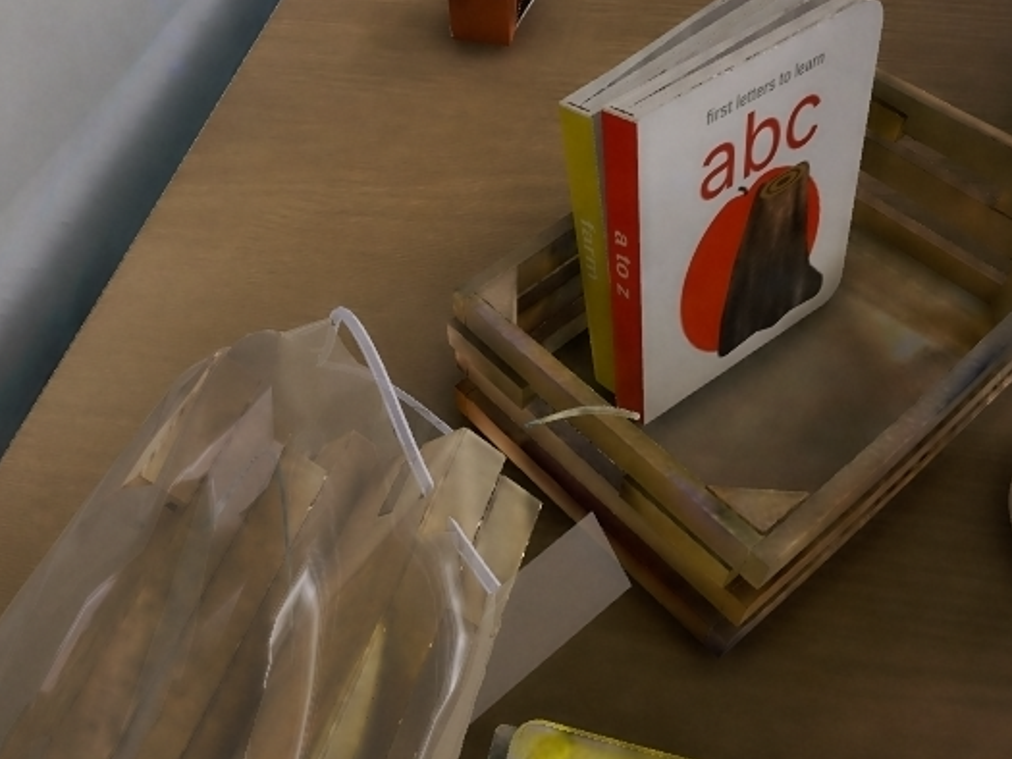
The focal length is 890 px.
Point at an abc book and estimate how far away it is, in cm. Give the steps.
Pixel: (714, 209)
Edges: (689, 394), (748, 29)
Apparent size = sqrt((748 - 689)^2 + (394 - 29)^2) = 370 px
Real size ≈ 10.5 cm
Depth = focal length * real size / apparent size = 890 * 10.5 / 370 = 25.3 cm
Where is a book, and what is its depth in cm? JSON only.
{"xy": [585, 164], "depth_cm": 22.7}
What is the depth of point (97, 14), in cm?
45.0
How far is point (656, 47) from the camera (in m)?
0.230
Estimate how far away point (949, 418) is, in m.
0.234
